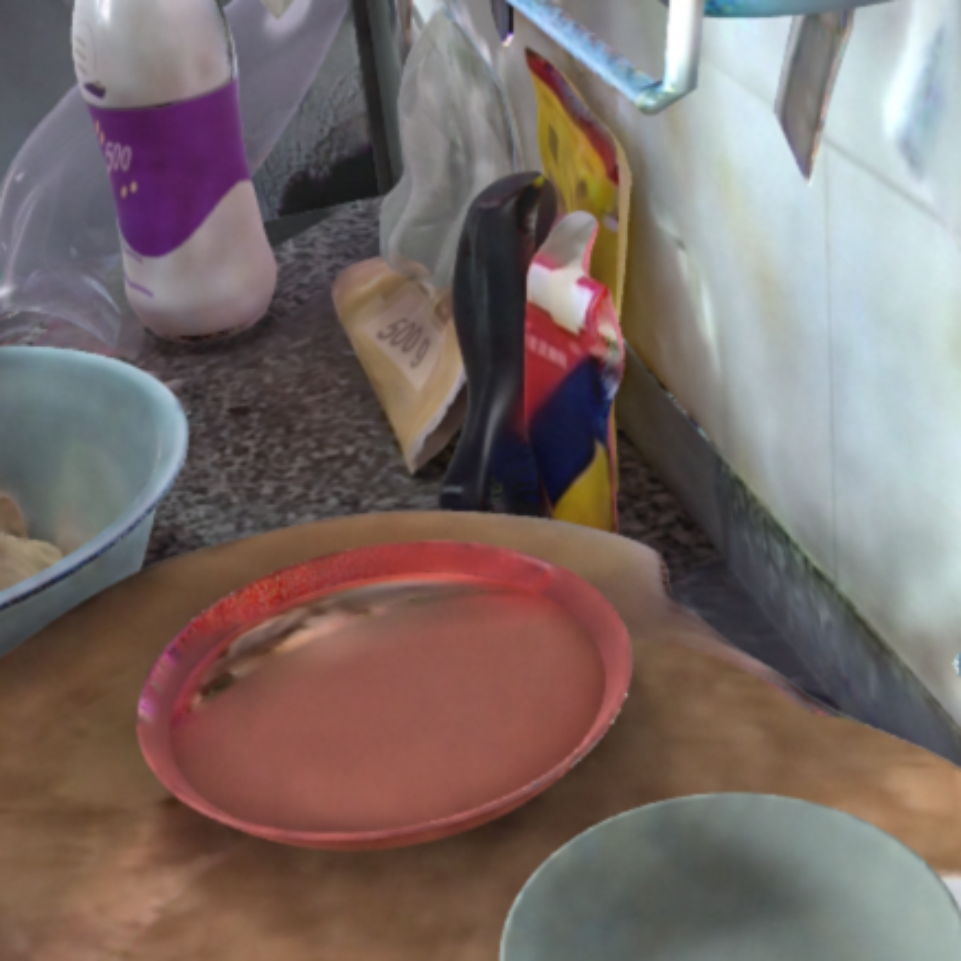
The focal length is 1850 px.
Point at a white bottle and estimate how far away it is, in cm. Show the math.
Location: (181, 119)
Opposite edges: (107, 171), (245, 145)
Size in pixels = √((245 − 107)² + (171 − 145)²) = 140 px
Actual size ≈ 8.7 cm
Distance = focal length × actual size ÷ size in pixels = 1850 × 8.7 ÷ 140 = 115.0 cm
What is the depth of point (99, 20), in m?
1.085
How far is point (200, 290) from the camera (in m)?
1.158
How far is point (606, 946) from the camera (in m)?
0.567
